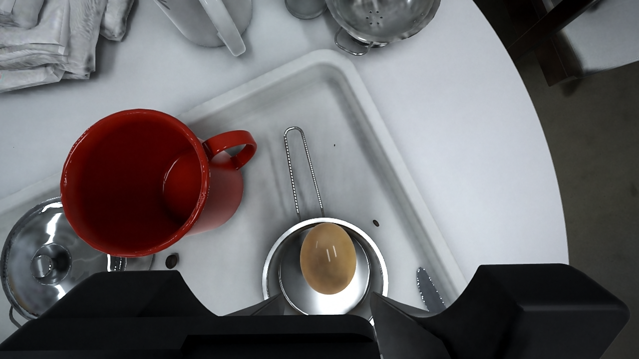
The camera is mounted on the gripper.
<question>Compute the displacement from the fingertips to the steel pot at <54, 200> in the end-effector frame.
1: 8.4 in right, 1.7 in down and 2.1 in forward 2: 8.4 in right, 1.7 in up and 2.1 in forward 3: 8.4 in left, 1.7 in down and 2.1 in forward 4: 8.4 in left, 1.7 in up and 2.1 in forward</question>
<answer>4</answer>
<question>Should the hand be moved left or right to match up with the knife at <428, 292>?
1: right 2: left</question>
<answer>1</answer>
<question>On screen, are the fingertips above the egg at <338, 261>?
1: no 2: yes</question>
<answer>1</answer>
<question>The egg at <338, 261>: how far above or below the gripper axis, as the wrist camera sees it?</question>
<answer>0.5 in up.</answer>
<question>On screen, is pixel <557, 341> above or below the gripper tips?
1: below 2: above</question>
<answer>1</answer>
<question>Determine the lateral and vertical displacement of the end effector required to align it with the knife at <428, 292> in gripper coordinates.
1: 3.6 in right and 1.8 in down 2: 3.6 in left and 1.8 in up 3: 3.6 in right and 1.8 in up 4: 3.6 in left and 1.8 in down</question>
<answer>1</answer>
